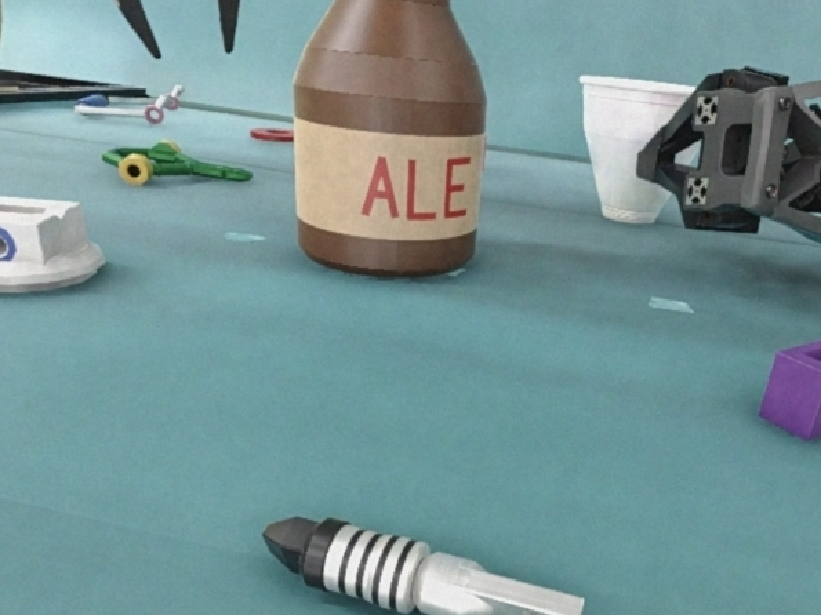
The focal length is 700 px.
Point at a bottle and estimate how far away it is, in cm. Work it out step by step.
Position in the image: (369, 106)
Edges: (293, 135), (485, 135)
Size in the image = 485 − 293 = 192 px
Real size ≈ 7.3 cm
Distance from the camera = focal length × real size ÷ size in the image = 700 × 7.3 ÷ 192 = 26.6 cm
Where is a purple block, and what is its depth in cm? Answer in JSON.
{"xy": [802, 403], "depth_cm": 18.6}
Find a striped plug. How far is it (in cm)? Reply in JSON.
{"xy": [507, 603], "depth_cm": 10.9}
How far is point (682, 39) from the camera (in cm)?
59.6
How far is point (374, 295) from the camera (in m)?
0.258
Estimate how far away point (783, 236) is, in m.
0.428
